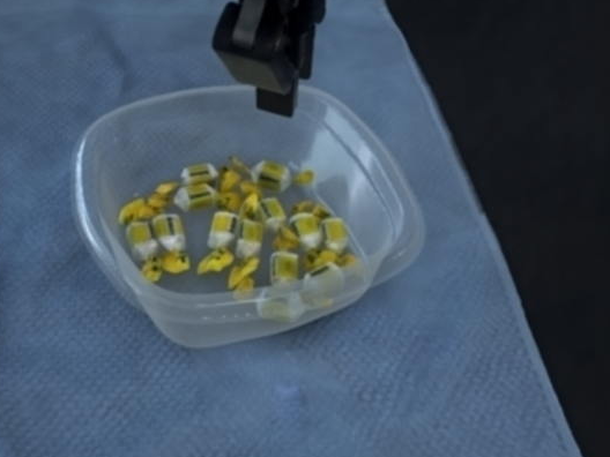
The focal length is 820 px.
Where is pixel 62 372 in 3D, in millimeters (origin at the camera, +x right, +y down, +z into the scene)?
(-119, 70, 404)

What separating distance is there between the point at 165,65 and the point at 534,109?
0.870 ft

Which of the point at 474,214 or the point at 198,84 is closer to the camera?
the point at 474,214

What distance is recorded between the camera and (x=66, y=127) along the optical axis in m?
0.53

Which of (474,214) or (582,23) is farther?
(582,23)

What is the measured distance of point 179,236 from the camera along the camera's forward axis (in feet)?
1.50

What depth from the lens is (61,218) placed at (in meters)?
0.47

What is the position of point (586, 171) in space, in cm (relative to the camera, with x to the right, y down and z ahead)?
(18.6, -3.8, 55.1)

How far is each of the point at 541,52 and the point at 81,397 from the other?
1.451 feet

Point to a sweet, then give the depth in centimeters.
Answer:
(261, 174), 49.7 centimeters

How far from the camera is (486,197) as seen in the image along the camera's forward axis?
0.53 meters

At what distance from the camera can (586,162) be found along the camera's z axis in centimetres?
55.8

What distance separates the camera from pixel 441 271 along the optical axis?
474mm

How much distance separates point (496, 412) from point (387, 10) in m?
0.37

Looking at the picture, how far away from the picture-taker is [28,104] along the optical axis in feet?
1.77

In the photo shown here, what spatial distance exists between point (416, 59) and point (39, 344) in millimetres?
355

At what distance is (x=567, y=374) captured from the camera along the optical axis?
17.21 inches
